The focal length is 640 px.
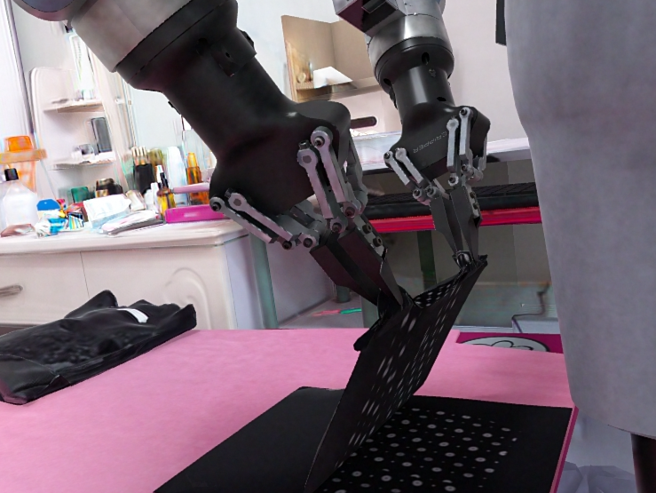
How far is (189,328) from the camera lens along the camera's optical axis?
0.94 m

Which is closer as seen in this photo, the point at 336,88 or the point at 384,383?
the point at 384,383

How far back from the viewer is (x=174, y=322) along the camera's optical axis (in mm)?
932

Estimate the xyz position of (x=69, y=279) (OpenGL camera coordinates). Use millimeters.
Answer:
(-528, -67, -1302)

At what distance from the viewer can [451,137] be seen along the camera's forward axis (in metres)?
0.51

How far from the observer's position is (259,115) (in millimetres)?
317

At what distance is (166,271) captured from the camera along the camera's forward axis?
1159 mm

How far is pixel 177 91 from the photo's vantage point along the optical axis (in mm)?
312

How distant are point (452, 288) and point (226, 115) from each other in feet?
0.75

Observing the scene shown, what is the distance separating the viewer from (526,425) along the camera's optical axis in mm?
512

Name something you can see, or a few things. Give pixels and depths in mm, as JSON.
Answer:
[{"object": "folded dark garment", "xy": [63, 344], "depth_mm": 838}]

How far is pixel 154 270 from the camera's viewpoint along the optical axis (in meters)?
1.18

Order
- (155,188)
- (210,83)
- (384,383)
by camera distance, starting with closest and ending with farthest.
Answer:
(210,83) < (384,383) < (155,188)

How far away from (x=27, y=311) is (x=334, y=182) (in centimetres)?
126.9

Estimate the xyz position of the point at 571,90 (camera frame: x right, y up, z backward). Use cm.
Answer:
(9.7, 6.2, -25.3)

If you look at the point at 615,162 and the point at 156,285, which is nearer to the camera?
the point at 615,162

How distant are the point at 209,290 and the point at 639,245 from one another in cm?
92.6

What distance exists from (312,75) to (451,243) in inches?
37.08
